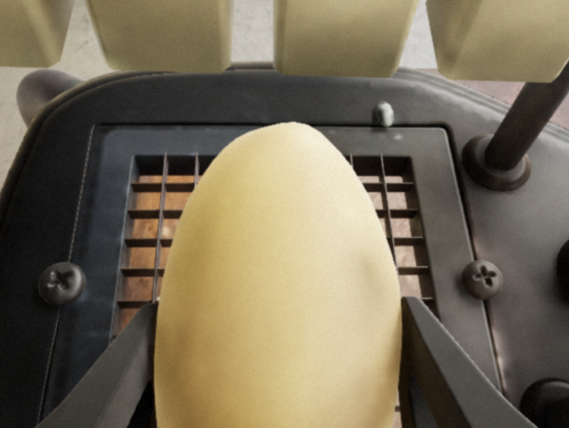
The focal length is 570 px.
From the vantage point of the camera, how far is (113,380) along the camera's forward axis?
0.09 meters

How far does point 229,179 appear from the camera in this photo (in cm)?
10.9

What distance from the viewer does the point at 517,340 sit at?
0.529 ft

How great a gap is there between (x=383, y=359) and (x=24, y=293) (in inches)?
4.40

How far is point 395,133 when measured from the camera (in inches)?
7.81

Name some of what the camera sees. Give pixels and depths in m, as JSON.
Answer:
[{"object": "peeled potato", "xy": [251, 392], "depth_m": 0.091}]

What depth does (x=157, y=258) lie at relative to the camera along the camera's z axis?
6.69 inches

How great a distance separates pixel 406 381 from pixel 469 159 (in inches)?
4.06

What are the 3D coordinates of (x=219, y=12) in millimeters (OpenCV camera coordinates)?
(-4, -11, 31)

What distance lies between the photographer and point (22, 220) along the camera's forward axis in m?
0.17

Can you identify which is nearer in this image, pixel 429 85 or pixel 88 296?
pixel 88 296

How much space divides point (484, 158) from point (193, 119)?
0.327ft

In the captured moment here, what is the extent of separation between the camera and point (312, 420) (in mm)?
91

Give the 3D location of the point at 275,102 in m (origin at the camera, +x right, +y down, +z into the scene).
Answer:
(-0.003, -0.040, 0.202)

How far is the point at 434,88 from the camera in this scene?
209 millimetres

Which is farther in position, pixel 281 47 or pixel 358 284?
pixel 358 284

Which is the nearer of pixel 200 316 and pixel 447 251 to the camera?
pixel 200 316
